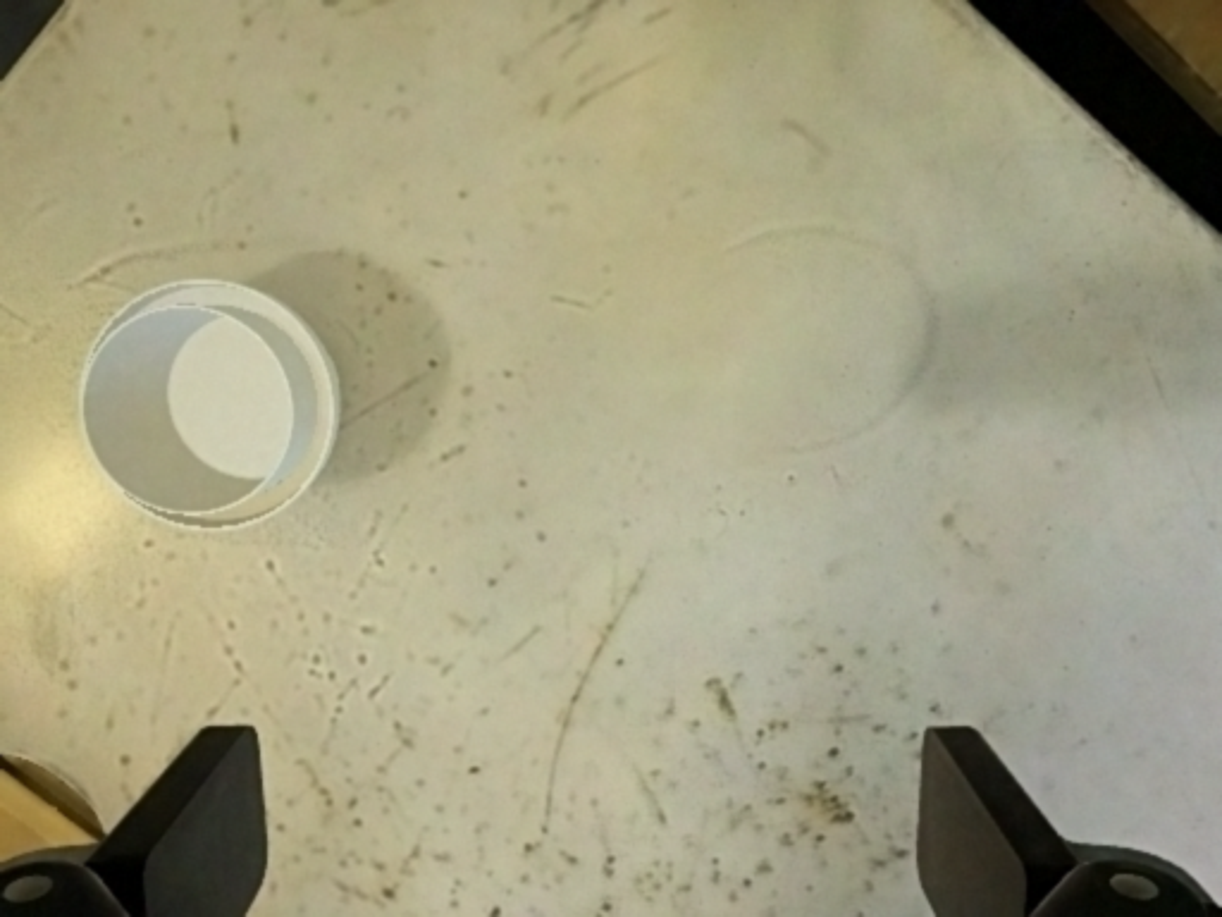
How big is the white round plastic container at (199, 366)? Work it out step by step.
Real span ≈ 6.9 cm
Opposite edges: (79, 404), (338, 404)
Apparent span = 338 - 79 = 259 px
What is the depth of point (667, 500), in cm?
38.9
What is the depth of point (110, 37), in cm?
36.4
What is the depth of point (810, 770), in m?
0.401
